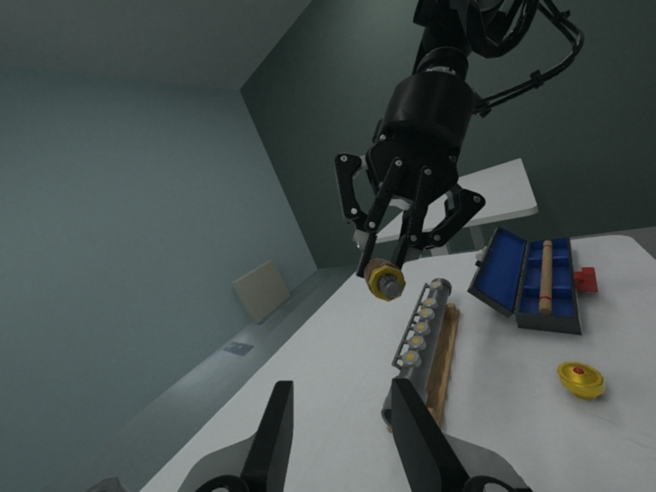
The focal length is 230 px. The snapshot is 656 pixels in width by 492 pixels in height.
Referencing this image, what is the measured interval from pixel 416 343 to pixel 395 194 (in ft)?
0.680

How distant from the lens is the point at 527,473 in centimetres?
19.5

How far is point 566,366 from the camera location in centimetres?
23.6

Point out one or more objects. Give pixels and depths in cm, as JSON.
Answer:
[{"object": "rod", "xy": [544, 284], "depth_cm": 35.1}, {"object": "case", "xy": [502, 269], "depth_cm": 41.4}, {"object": "yellow cap", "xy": [578, 373], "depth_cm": 22.4}]

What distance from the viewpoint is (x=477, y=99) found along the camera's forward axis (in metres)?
0.234

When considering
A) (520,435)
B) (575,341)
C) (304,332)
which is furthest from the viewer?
(304,332)

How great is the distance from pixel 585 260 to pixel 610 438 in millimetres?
329

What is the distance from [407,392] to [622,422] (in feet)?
0.935

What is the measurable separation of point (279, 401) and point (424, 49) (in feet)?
1.111

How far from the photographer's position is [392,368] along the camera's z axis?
1.151ft

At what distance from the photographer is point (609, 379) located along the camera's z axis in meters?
0.234

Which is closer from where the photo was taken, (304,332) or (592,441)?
(592,441)

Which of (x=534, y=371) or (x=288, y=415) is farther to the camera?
(x=534, y=371)

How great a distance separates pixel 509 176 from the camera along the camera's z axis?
1.203m

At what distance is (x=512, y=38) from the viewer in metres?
0.196

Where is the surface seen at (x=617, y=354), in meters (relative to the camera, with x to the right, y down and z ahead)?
(0.317, 0.118, 0.252)

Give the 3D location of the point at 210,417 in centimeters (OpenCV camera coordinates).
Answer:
(-78.9, 115.1, 155.0)

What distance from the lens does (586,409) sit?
219 millimetres
